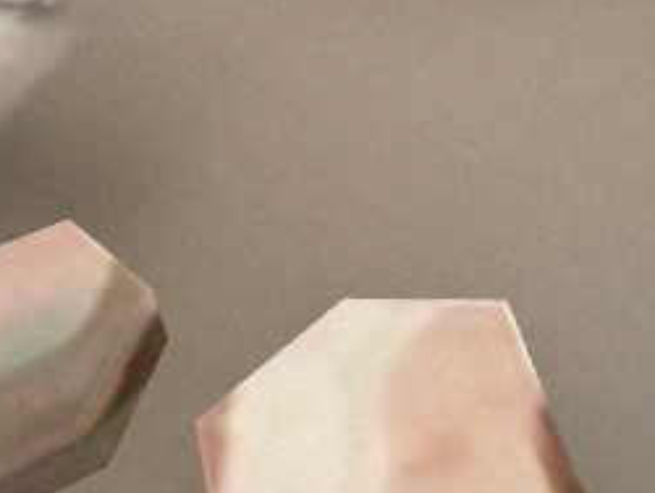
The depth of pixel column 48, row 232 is 9.9 centimetres.
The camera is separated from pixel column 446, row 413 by 8.4 centimetres.
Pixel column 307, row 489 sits 7.7 centimetres from the camera.
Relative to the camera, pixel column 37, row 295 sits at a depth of 9.2 centimetres.
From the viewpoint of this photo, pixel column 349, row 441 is 8.1 centimetres away.
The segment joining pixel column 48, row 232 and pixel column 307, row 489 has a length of 5.6 centimetres.
